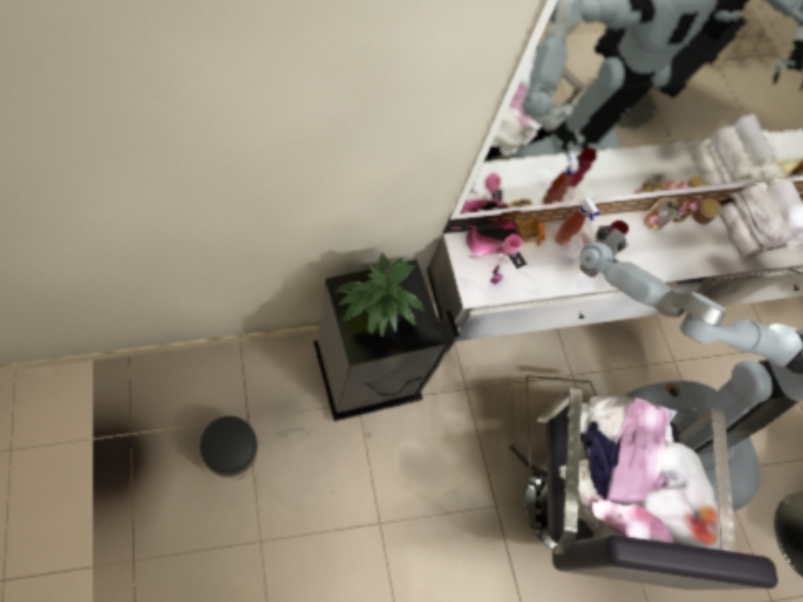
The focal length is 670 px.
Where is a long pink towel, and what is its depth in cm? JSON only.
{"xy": [637, 453], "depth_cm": 238.2}
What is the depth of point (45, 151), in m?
1.775
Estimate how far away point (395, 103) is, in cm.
181.0
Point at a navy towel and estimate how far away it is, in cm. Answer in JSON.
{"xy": [593, 440], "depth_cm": 244.6}
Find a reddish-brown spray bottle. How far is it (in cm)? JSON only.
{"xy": [566, 229], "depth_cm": 243.6}
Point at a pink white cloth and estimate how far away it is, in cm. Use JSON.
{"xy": [616, 518], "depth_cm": 227.8}
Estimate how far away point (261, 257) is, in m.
2.515
